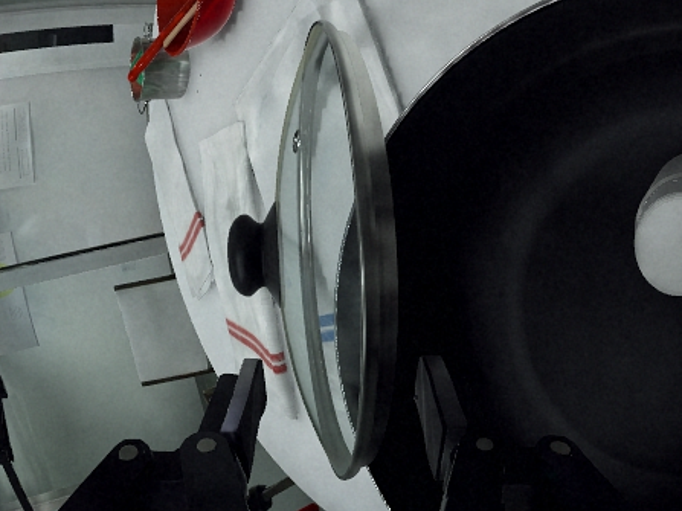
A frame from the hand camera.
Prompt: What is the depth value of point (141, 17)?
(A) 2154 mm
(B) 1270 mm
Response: B

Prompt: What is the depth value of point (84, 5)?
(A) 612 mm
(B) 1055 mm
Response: B

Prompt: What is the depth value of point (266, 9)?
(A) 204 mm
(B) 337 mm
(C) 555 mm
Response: B

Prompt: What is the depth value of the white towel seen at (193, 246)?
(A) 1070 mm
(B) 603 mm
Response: B

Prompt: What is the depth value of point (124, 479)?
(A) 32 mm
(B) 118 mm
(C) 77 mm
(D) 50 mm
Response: C

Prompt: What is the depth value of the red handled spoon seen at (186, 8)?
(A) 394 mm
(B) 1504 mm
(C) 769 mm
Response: A

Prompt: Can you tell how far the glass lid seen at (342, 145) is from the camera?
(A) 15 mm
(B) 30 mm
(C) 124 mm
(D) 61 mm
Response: C

